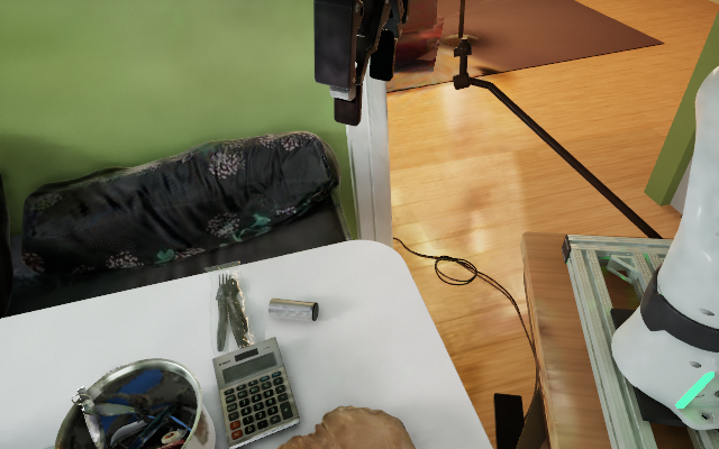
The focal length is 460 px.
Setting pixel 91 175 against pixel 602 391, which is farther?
pixel 91 175

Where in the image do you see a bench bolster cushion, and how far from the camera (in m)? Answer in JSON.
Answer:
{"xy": [212, 182], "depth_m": 1.216}

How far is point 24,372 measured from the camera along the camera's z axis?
0.752 metres

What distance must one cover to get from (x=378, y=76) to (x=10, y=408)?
0.751m

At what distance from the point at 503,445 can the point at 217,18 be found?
1.319 metres

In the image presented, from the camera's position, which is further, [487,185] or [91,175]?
[487,185]

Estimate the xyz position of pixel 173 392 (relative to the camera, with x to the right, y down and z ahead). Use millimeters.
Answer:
(-272, 246, 666)

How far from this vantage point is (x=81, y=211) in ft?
3.871

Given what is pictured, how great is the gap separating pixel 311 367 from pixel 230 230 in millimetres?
677

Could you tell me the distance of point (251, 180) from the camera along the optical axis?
47.92 inches

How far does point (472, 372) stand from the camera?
1.497 metres

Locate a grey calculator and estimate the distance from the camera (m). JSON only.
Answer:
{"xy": [264, 391], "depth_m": 0.677}

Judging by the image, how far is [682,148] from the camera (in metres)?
1.872

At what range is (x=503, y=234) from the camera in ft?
6.518

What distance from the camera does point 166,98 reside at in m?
1.239

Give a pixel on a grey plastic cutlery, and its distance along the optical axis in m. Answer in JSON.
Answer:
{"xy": [231, 311], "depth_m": 0.794}

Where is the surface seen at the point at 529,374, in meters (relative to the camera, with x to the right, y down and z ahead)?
(0.552, 0.486, 1.476)

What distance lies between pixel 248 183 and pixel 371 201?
0.473 meters

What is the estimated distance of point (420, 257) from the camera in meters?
1.915

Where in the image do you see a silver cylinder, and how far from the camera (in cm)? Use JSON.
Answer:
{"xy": [308, 313], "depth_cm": 76.7}
